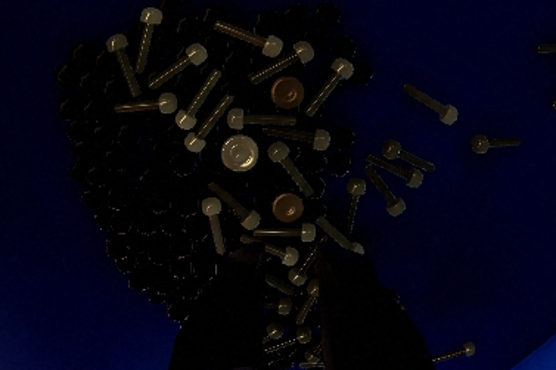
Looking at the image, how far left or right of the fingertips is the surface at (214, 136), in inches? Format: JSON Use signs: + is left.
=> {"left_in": 0.8}
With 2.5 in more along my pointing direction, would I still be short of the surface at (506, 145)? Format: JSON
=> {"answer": false}
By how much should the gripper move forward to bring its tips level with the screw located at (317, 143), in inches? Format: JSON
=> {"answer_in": 0.9}
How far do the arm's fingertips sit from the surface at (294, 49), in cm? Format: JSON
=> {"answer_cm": 6.0}
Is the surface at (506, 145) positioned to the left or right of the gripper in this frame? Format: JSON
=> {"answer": "right"}
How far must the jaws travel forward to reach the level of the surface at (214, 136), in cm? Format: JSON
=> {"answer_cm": 3.0}
